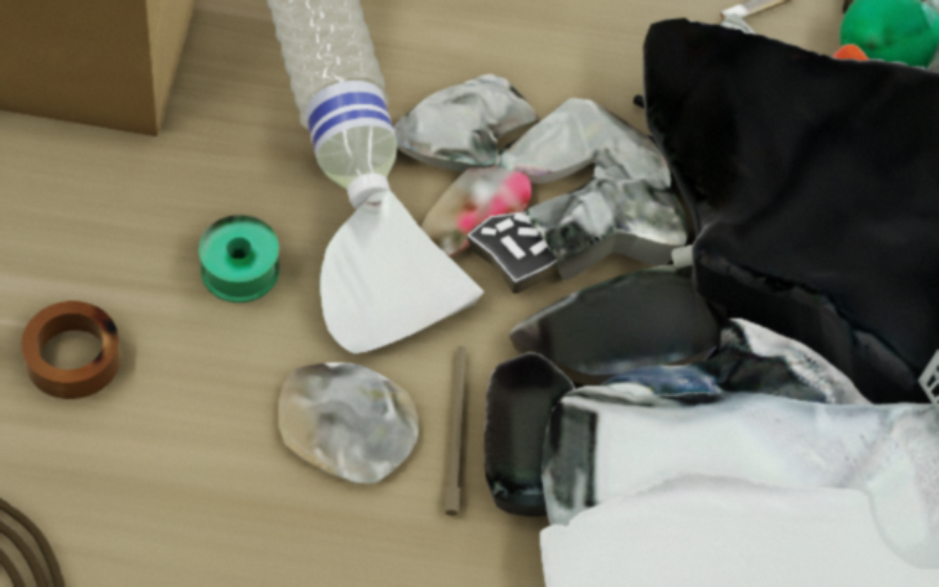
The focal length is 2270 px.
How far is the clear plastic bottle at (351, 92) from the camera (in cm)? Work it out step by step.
Real size ~ 5.9 cm
Opposite edges: (297, 109), (384, 83)
Size in the image = sqrt((384 - 297)**2 + (109 - 83)**2) = 91 px
Distance from the camera = focal length * real size / size in the image = 2270 * 5.9 / 91 = 147.2 cm
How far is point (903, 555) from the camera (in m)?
1.259
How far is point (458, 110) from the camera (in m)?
1.463
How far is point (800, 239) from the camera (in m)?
1.354
